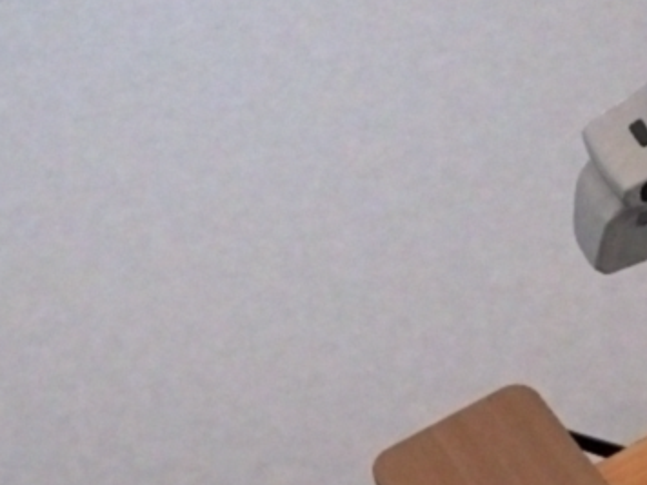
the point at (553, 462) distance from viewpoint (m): 1.38
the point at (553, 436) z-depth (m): 1.39
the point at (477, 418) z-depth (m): 1.41
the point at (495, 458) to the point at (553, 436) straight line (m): 0.05
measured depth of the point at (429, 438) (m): 1.41
